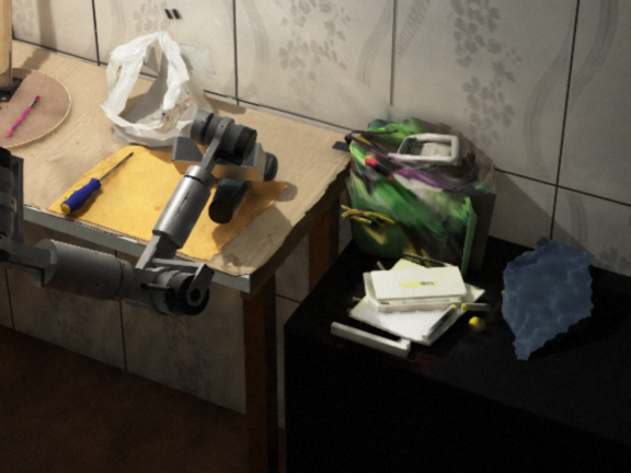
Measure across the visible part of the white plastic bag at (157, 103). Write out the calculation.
Real size ≈ 22.0 cm
Edges: (156, 146), (159, 31)
Size in pixels = √((159 − 156)² + (146 − 31)²) = 115 px
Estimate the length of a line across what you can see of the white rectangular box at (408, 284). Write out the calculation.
Real size ≈ 15.4 cm
Edges: (373, 286), (463, 281)
Size in pixels = √((463 − 373)² + (286 − 281)²) = 90 px
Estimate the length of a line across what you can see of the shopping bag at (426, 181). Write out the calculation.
Real size ≈ 19.0 cm
Edges: (396, 220), (464, 136)
Size in pixels = √((464 − 396)² + (220 − 136)²) = 108 px
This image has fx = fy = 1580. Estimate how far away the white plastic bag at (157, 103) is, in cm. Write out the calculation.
Depth = focal length × real size / size in pixels = 1580 × 22.0 / 115 = 302.3 cm
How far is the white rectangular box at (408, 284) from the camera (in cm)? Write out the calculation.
Depth = focal length × real size / size in pixels = 1580 × 15.4 / 90 = 270.4 cm
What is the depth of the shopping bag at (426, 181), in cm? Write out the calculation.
Depth = focal length × real size / size in pixels = 1580 × 19.0 / 108 = 278.0 cm
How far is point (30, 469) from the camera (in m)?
3.409
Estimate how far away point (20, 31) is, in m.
3.223
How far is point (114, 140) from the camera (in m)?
2.923
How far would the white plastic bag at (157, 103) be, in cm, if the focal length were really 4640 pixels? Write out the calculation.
Depth = focal length × real size / size in pixels = 4640 × 22.0 / 115 = 887.7 cm
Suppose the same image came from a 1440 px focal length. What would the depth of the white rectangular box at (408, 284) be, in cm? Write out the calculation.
Depth = focal length × real size / size in pixels = 1440 × 15.4 / 90 = 246.4 cm
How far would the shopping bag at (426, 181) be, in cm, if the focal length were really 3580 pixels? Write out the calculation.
Depth = focal length × real size / size in pixels = 3580 × 19.0 / 108 = 629.8 cm
